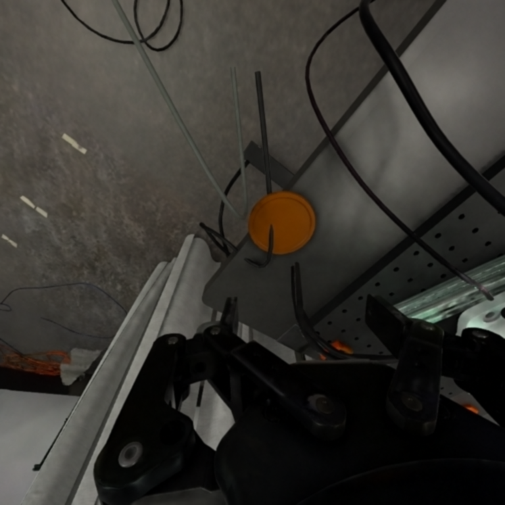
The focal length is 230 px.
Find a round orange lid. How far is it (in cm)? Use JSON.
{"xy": [287, 223], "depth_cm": 23.7}
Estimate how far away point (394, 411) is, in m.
0.065
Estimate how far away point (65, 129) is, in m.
0.946
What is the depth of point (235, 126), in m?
0.947
